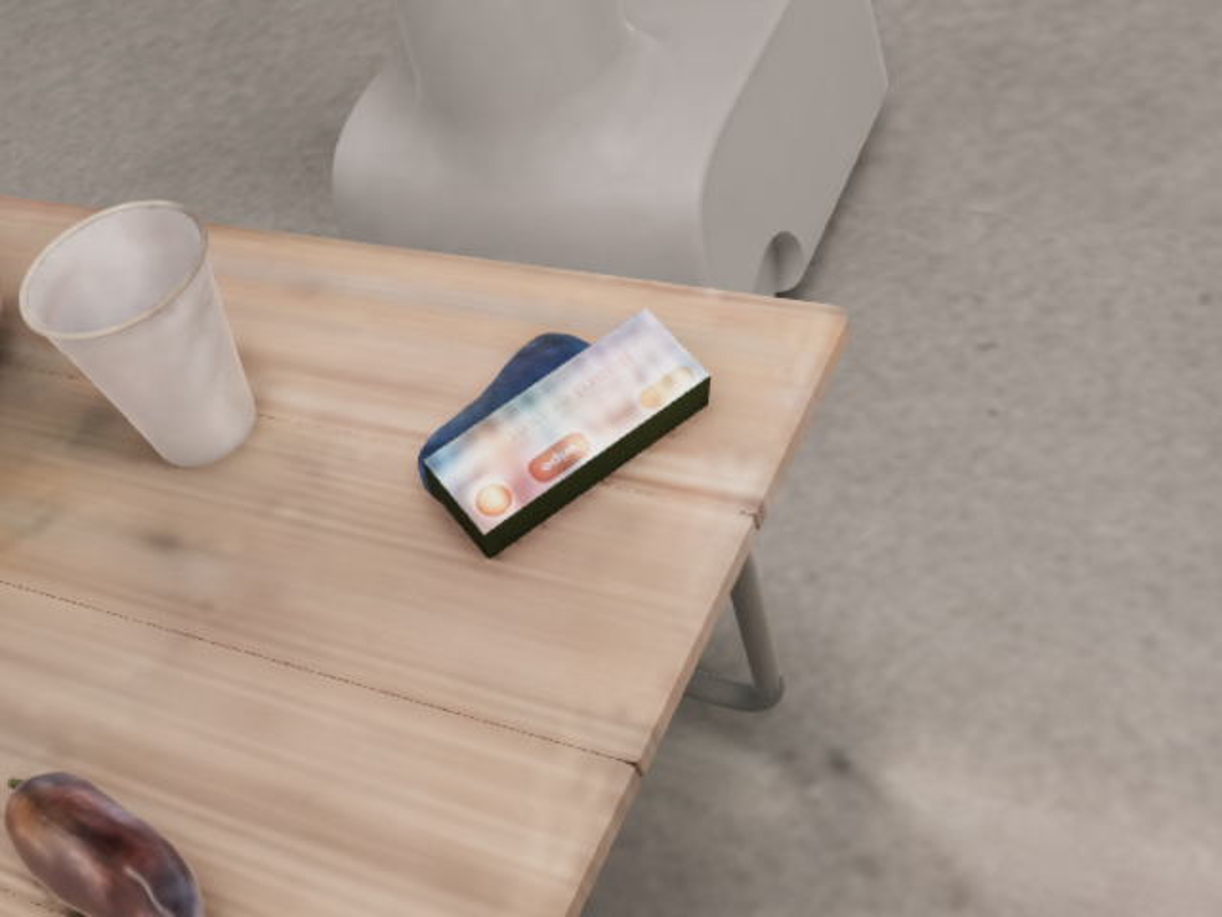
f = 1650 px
Query: What would the whitish cup near (113, 266) measure tip to tip? Tell me briefly.
Result: Estimated 143mm.
Query: gripper aperture needed for the whitish cup near (113, 266)? Tell me briefly.
Result: 87mm wide.
Query: Give me the depth of the dark vegetable near (92, 830). Tell me briefly.
Result: That's 735mm.
